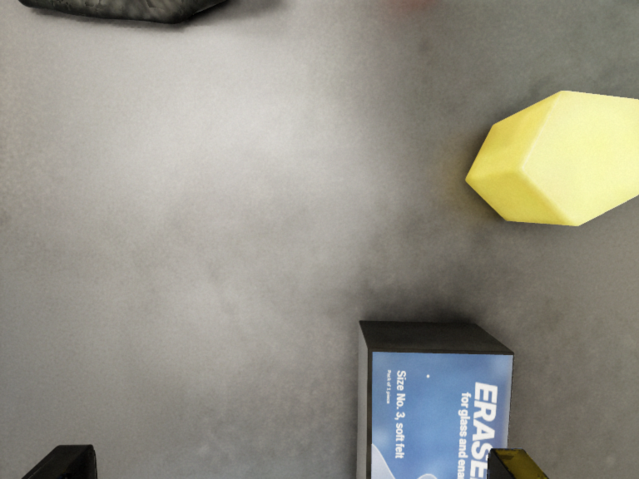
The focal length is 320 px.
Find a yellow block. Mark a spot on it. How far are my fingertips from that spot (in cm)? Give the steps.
Where the fingertips would meet: at (296, 440), depth ≈ 8.4 cm
Yellow block: at (591, 139), depth ≈ 9.6 cm
Ahead = object depth − fingertip depth = 9.6 − 8.4 = 1.2 cm
Right of the fingertips ≈ 8.7 cm
Down from the fingertips ≈ -8.2 cm
Distance = √(ahead² + right² + down²) = √(1.2² + 8.7² + (-8.2)²) = 12.0 cm
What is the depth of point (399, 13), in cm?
13.2
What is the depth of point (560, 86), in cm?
13.3
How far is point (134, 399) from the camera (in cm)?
15.1
